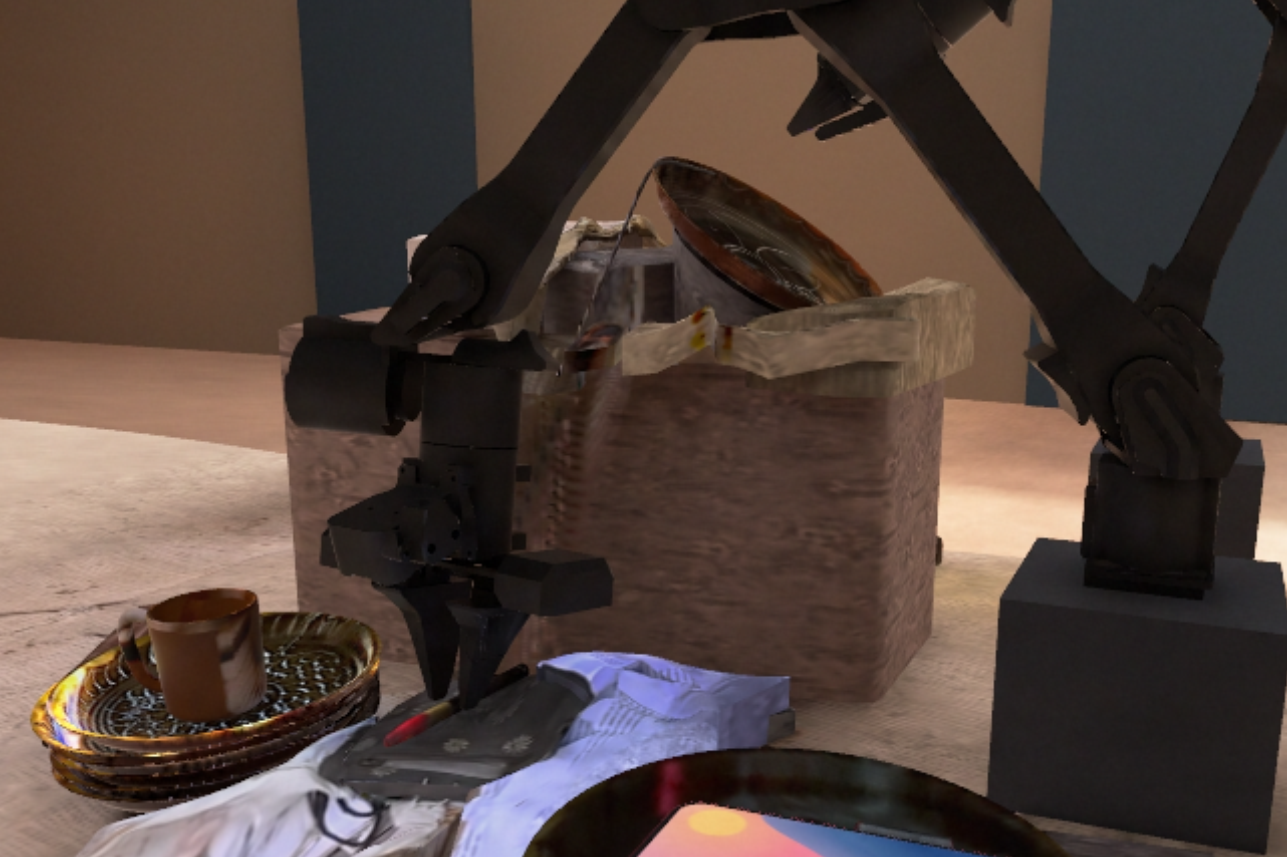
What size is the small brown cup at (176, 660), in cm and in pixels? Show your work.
True size ≈ 8.3 cm
Edge pixels: (130, 668), (262, 646)
Size in pixels = √((262 − 130)² + (668 − 646)²) = 134 px
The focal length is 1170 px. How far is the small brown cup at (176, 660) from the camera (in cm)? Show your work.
Distance = focal length × true size ÷ size in pixels = 1170 × 8.3 ÷ 134 = 72.5 cm
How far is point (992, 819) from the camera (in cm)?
43.9
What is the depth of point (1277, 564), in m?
0.69
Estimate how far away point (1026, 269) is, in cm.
61.1
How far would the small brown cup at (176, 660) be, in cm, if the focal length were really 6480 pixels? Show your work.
Distance = focal length × true size ÷ size in pixels = 6480 × 8.3 ÷ 134 = 401.4 cm
